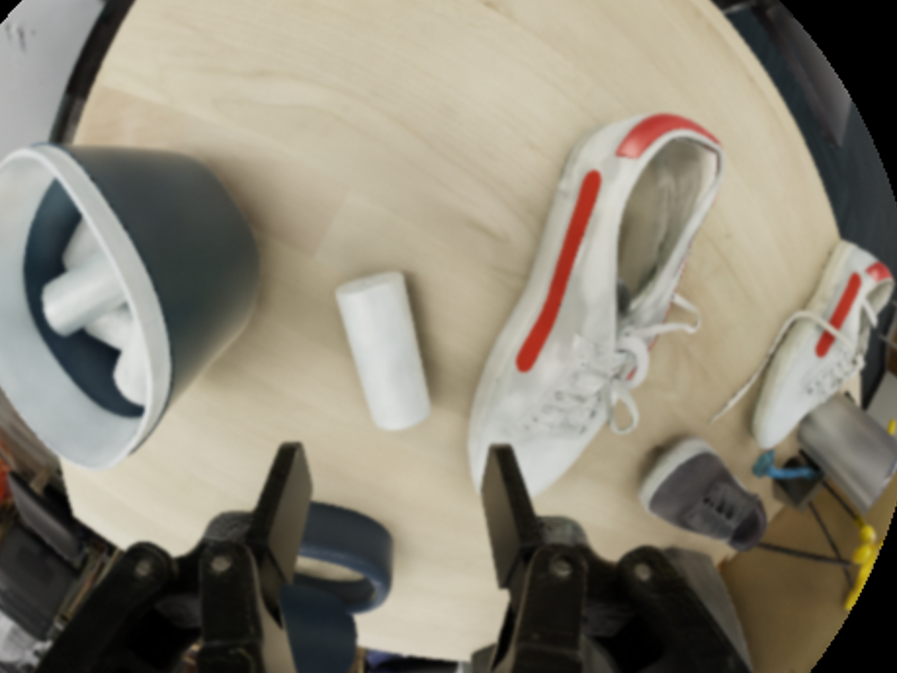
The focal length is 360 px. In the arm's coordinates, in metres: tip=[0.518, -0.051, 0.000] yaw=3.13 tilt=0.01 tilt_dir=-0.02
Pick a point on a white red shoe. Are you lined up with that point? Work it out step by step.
White red shoe: at (602, 333)
Spot straight below the gripper: (397, 354)
Error right in the picture ≈ 0.080 m
Error up in the picture ≈ 0.030 m
Picture right, in the arm's axes = (cos(yaw), sin(yaw)) = (cos(3.13), sin(3.13)) = (-1.000, 0.012)
Picture up, in the arm's axes = (-sin(yaw), cos(yaw)) = (-0.012, -1.000)
Move = error right × picture right + error up × picture up = 0.080 × (-1.000, 0.012) + 0.030 × (-0.012, -1.000) = (-0.080, -0.029) m
Target = tip + move = (0.518, -0.051) + (-0.080, -0.029) = (0.438, -0.080) m
Length of the move = √((-0.080)² + (-0.029)²) = 0.085 m
Lined up (within 0.02 m)? 0.085 ≥ 0.02, so no
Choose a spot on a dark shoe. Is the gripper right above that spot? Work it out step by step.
Dark shoe: at (694, 482)
Spot straight below the gripper: (397, 354)
Error right in the picture ≈ 0.239 m
Error up in the picture ≈ -0.108 m
Picture right, in the arm's axes = (cos(yaw), sin(yaw)) = (cos(3.13), sin(3.13)) = (-1.000, 0.012)
Picture up, in the arm's axes = (-sin(yaw), cos(yaw)) = (-0.012, -1.000)
Move = error right × picture right + error up × picture up = 0.239 × (-1.000, 0.012) + (-0.108) × (-0.012, -1.000) = (-0.238, 0.111) m
Target = tip + move = (0.518, -0.051) + (-0.238, 0.111) = (0.280, 0.060) m
Length of the move = √((-0.238)² + 0.111²) = 0.263 m
Lined up (within 0.02 m)? 0.263 ≥ 0.02, so no
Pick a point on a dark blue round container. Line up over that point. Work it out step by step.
Dark blue round container: at (169, 280)
Spot straight below the gripper: (397, 354)
Error right in the picture ≈ -0.074 m
Error up in the picture ≈ 0.055 m
Picture right, in the arm's axes = (cos(yaw), sin(yaw)) = (cos(3.13), sin(3.13)) = (-1.000, 0.012)
Picture up, in the arm's axes = (-sin(yaw), cos(yaw)) = (-0.012, -1.000)
Move = error right × picture right + error up × picture up = -0.074 × (-1.000, 0.012) + 0.055 × (-0.012, -1.000) = (0.073, -0.056) m
Target = tip + move = (0.518, -0.051) + (0.073, -0.056) = (0.591, -0.107) m
Length of the move = √(0.073² + (-0.056)²) = 0.092 m
Lined up to begin with (within 0.02 m)? 0.092 ≥ 0.02, so no
